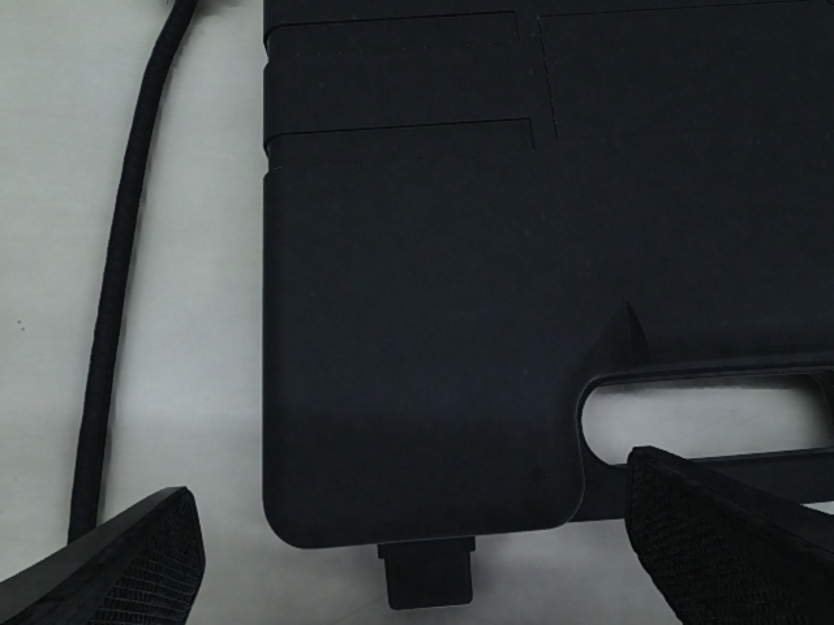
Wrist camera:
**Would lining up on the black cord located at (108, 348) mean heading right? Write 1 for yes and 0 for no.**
0

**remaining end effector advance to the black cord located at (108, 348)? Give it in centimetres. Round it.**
The black cord located at (108, 348) is 8 centimetres ahead.

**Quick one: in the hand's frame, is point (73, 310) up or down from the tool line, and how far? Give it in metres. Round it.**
In the end effector's frame, the vertical correction needed to align with point (73, 310) is 0.03 metres up.

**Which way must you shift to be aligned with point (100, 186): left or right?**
Left for point (100, 186).

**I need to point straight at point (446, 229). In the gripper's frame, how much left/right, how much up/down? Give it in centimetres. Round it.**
The sideways and vertical offset from the gripper's axis to point (446, 229) is 1 centimetre right and 6 centimetres up.

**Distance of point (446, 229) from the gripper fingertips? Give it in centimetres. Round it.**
It's 7 centimetres.

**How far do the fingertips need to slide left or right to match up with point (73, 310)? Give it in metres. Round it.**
0.13 metres left, approximately.

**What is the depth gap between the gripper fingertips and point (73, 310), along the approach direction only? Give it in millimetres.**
It's 92 millimetres.

